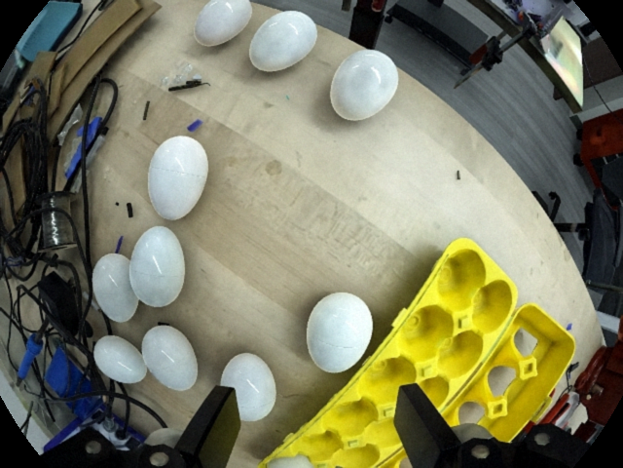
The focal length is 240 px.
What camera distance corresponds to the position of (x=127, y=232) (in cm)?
18.1

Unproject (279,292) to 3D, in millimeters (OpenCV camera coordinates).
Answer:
(-24, 45, 182)

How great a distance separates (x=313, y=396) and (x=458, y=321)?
0.14m

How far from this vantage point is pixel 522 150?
1082mm

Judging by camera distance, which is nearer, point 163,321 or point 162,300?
point 162,300

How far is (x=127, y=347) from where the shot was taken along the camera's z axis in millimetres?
165

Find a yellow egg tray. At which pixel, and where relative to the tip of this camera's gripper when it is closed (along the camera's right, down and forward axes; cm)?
[455,353], offset (12.9, 4.3, 9.7)

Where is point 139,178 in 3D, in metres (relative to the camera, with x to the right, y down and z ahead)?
(-0.157, -0.050, 0.179)

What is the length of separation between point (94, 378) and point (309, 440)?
0.26m

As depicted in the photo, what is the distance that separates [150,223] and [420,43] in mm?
1669

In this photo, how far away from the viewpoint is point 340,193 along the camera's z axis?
0.18 metres

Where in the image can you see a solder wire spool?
[59, 232]

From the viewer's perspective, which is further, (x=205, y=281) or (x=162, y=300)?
(x=205, y=281)

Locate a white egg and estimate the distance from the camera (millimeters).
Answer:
[166, 279], 146 millimeters

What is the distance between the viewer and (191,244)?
181 millimetres

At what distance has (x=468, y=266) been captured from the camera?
0.17 m

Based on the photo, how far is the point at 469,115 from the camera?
3.537ft

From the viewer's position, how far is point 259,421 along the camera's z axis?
0.19 metres

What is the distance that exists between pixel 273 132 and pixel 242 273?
113mm
